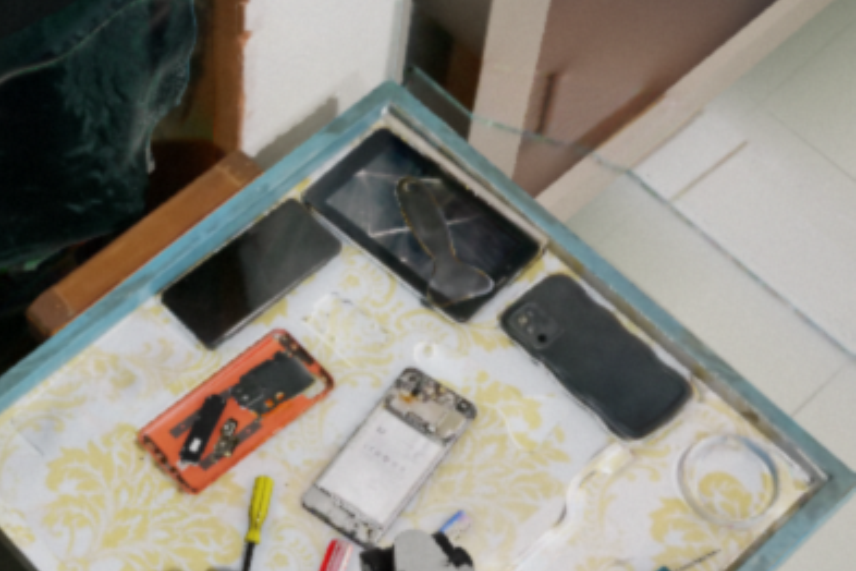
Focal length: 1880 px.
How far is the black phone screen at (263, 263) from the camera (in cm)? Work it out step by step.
True size ≈ 16.5 cm
Edges: (183, 325), (320, 220)
Size in the image = √((320 - 183)² + (325 - 220)²) = 173 px
Depth = focal length · true size / size in the image = 1880 · 16.5 / 173 = 179.3 cm
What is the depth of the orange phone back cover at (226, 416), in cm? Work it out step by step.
True size ≈ 16.7 cm
Edges: (163, 466), (308, 353)
Size in the image = √((308 - 163)² + (466 - 353)²) = 184 px
Depth = focal length · true size / size in the image = 1880 · 16.7 / 184 = 170.6 cm
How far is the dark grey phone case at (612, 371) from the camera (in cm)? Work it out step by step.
True size ≈ 17.0 cm
Edges: (526, 292), (668, 423)
Size in the image = √((668 - 526)² + (423 - 292)²) = 193 px
Depth = focal length · true size / size in the image = 1880 · 17.0 / 193 = 165.6 cm
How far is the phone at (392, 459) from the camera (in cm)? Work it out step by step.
True size ≈ 7.6 cm
Edges: (355, 430), (424, 484)
Size in the image = √((424 - 355)² + (484 - 430)²) = 88 px
Depth = focal length · true size / size in the image = 1880 · 7.6 / 88 = 162.4 cm
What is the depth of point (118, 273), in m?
1.694
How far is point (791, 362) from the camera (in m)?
2.169
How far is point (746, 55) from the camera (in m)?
2.323
